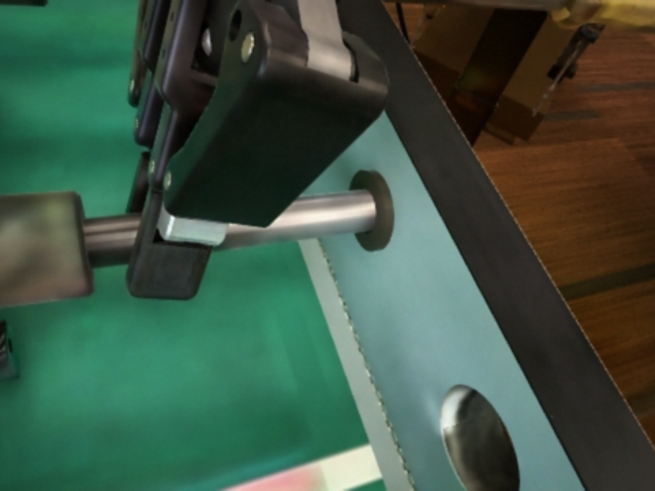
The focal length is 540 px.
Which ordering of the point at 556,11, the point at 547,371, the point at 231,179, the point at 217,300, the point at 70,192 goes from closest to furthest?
1. the point at 231,179
2. the point at 547,371
3. the point at 70,192
4. the point at 217,300
5. the point at 556,11

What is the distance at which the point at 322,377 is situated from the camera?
24.3cm

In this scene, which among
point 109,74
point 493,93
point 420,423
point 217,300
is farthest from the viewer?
point 493,93

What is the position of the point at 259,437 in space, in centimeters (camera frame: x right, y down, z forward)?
(-2.7, 7.8, 22.2)

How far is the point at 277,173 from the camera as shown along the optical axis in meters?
0.120

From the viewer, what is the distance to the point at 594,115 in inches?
71.09

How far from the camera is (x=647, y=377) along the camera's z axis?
122.3 cm

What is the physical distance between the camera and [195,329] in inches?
9.55

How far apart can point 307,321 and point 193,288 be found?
0.298 ft

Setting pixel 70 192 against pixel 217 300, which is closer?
pixel 70 192

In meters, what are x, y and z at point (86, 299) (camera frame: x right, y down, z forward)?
(-0.104, 0.023, 0.239)

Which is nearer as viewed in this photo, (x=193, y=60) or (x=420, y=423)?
(x=193, y=60)

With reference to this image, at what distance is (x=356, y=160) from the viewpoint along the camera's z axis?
0.704 feet

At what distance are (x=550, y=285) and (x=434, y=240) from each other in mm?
37

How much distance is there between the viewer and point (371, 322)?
22.2cm

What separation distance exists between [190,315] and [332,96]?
170 mm

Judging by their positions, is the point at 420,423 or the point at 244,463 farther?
the point at 244,463

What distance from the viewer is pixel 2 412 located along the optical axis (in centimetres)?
20.7

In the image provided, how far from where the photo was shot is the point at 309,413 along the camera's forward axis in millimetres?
232

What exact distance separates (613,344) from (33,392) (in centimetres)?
131.7

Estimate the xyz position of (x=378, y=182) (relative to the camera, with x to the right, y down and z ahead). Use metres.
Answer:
(0.018, -0.023, 0.194)

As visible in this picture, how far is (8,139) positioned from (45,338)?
114mm

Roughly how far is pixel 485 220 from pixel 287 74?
0.313 feet
